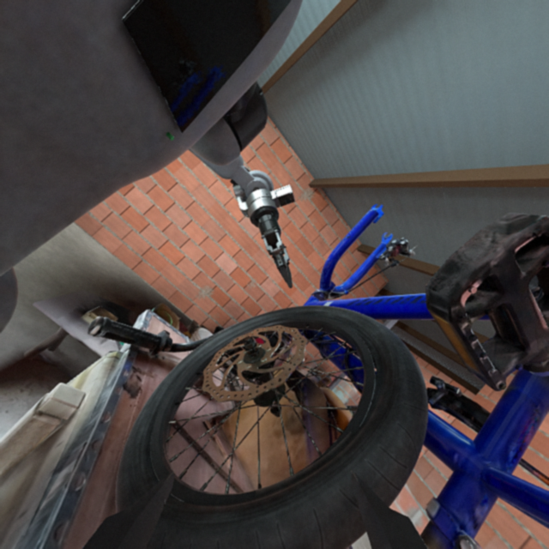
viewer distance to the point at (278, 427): 0.438 metres
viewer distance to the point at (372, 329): 0.334 metres
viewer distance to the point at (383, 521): 0.086 metres
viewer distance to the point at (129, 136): 0.135 metres
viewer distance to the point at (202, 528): 0.168 metres
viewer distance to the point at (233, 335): 0.473 metres
